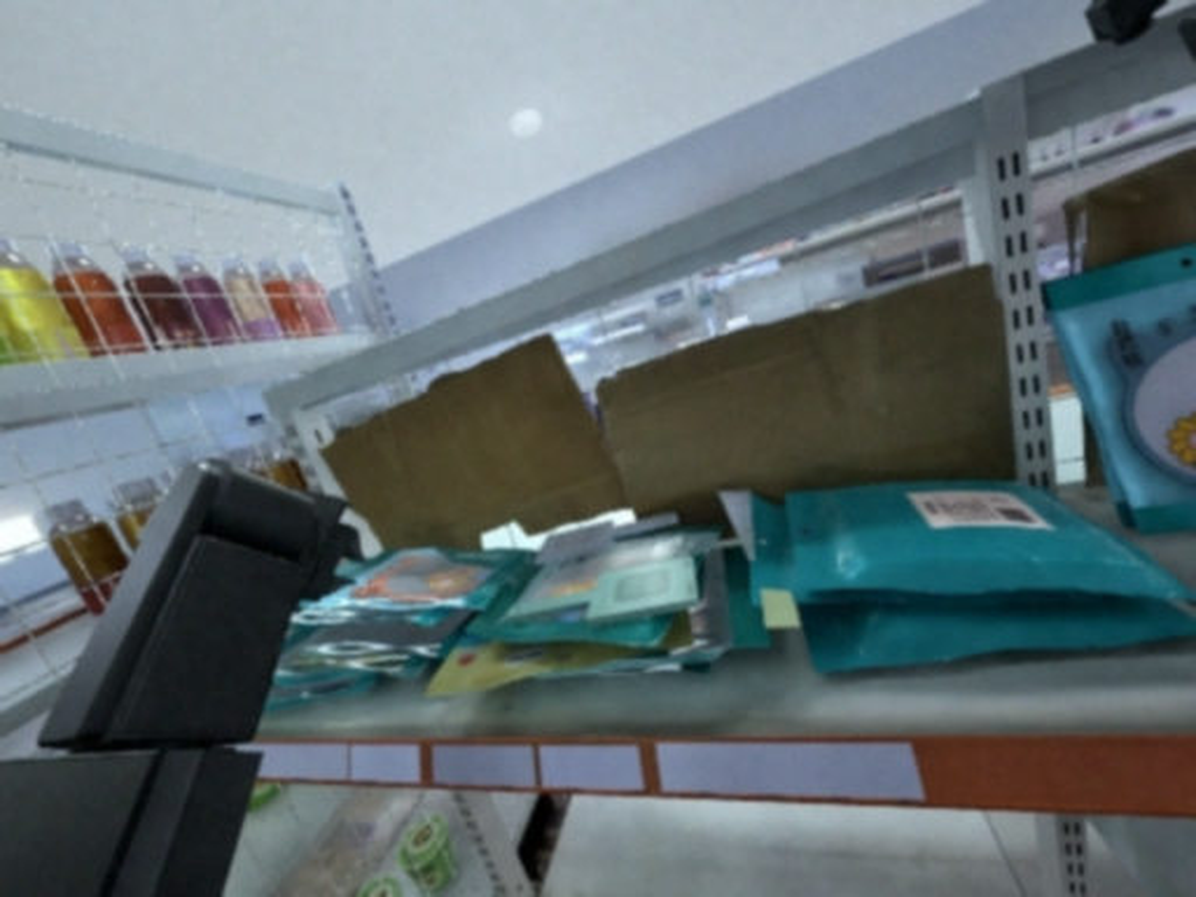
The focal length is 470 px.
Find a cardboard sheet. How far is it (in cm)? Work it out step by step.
Position in the image: (473, 447)
Edge pixels: (435, 378), (496, 530)
Span in the image = sqrt((496 - 435)^2 + (530 - 378)^2) = 164 px
Physical span: about 23.1 cm
Distance from the camera = focal length * physical span / span in the image = 470 * 23.1 / 164 = 66.2 cm
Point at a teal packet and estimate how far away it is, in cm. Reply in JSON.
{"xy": [407, 571], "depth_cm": 58.9}
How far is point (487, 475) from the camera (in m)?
0.65
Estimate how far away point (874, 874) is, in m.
0.88
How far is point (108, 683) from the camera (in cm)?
21.8
